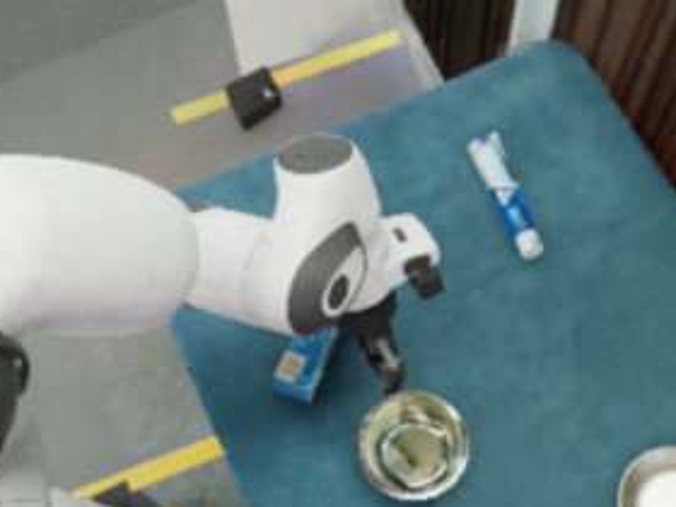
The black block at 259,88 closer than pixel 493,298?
no
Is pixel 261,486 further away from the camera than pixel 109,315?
yes
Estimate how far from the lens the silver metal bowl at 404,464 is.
1.13 m
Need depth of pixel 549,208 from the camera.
1.27 m
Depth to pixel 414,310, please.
1.22 m
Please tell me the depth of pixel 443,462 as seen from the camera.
1.13 m
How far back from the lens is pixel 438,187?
1.29 m
